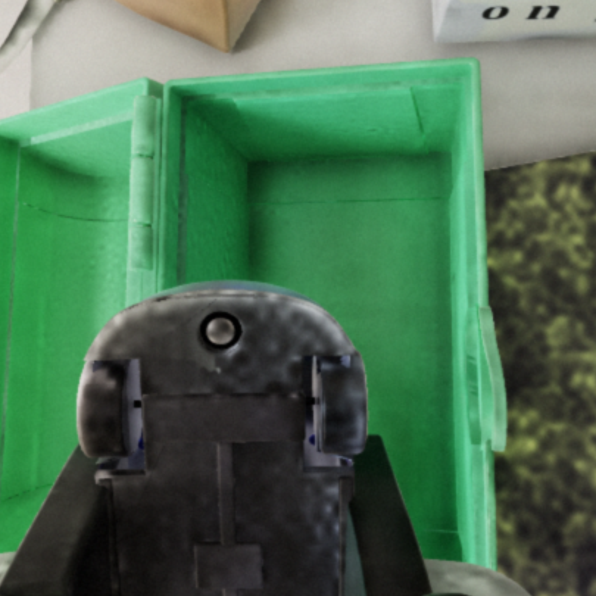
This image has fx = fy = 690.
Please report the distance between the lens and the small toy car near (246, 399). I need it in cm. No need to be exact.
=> 8 centimeters
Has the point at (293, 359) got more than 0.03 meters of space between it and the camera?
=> yes
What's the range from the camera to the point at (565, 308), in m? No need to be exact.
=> 0.21 meters
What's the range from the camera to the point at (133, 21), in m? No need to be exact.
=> 0.24 meters
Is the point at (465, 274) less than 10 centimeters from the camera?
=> no
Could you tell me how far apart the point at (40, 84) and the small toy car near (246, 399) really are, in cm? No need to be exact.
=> 20 centimeters
